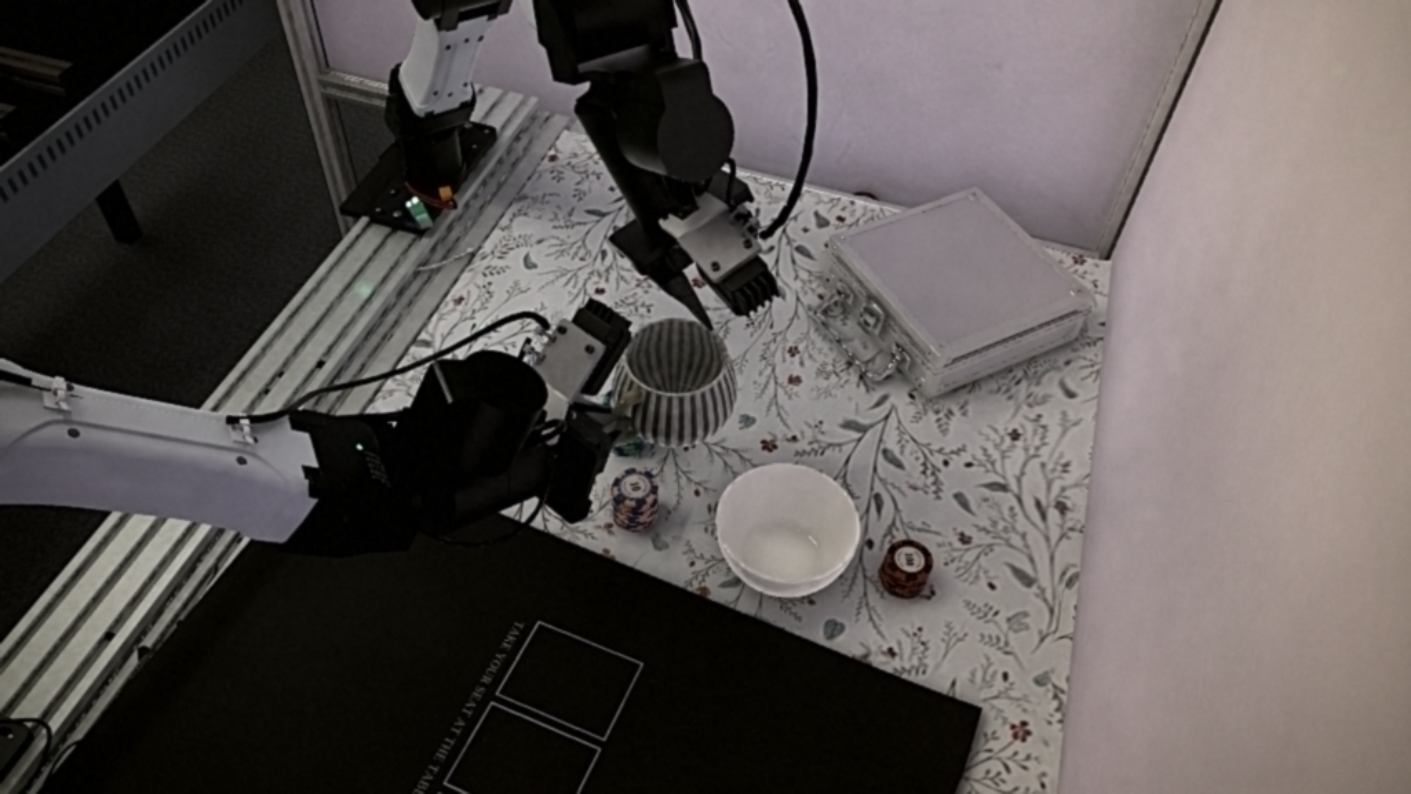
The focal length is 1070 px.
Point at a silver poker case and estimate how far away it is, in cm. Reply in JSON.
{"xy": [955, 275], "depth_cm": 110.6}
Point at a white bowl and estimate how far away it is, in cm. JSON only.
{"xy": [787, 546], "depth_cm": 94.8}
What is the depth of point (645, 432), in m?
0.87
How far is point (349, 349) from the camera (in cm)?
107.0
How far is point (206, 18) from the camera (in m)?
1.45
